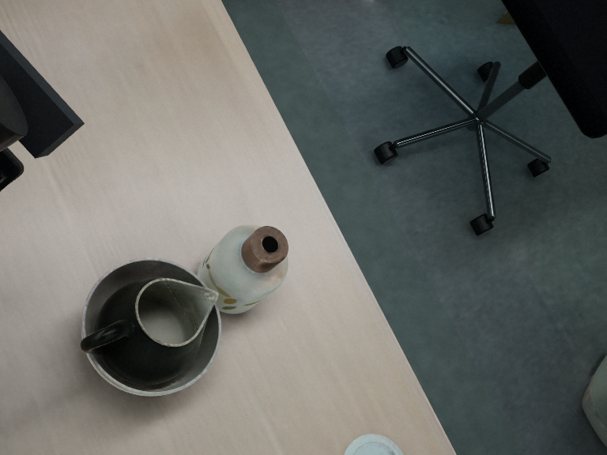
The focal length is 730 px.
point (x=70, y=406) vs point (x=62, y=10) farther:
point (x=62, y=10)
estimated depth of point (x=69, y=423):
60.3 cm
camera depth of the office chair near (x=565, y=56):
146.0 cm
point (x=67, y=82) depth:
71.8 cm
farther target (point (x=54, y=178), point (x=283, y=148)):
point (x=283, y=148)
the black pitcher near (x=165, y=338) to the office chair near (x=565, y=56) dist:
113.3 cm
range to the black pitcher near (x=165, y=338):
64.3 cm
